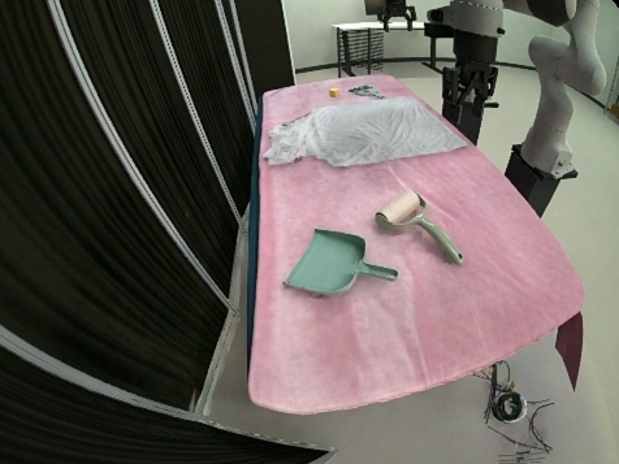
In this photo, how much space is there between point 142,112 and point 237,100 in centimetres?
76.7

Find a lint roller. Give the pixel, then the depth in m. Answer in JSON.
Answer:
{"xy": [394, 211], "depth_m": 0.527}

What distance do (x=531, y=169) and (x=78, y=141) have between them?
1.200 metres

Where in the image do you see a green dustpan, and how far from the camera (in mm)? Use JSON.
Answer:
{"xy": [342, 256], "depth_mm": 522}

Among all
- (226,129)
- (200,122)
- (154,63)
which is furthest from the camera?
(226,129)

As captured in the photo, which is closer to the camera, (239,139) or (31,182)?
(31,182)

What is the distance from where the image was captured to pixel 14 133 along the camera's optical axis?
10.10 inches

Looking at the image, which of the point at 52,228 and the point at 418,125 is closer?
the point at 52,228

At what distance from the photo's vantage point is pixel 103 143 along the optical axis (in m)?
0.481

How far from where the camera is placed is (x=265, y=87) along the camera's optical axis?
1.858 meters

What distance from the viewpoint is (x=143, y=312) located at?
63.4 cm

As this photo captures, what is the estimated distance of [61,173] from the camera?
1.260 feet

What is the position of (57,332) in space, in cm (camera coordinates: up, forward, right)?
(-21.0, 36.3, -52.9)

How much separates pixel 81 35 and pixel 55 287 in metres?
0.585

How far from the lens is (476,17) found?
0.246 metres

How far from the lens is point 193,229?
91.8cm

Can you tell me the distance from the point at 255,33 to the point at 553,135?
1.871 m

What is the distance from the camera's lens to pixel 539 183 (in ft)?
1.990

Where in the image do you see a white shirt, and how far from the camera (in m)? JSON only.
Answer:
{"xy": [407, 128], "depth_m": 0.820}

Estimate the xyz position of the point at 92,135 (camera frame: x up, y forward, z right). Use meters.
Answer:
(0.223, 0.448, -0.490)
